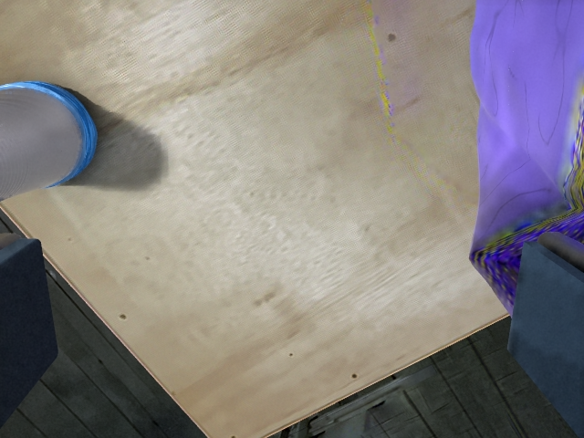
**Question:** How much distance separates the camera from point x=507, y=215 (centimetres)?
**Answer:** Roughly 14.5 cm

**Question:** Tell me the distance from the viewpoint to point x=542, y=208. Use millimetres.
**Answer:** Roughly 129 mm

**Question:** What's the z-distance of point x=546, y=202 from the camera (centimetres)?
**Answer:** Roughly 12.9 cm

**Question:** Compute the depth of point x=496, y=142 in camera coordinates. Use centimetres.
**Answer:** Roughly 19.0 cm

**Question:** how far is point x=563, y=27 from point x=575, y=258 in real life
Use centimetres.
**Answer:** Roughly 8.3 cm

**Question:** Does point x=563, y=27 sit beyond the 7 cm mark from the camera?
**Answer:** Yes

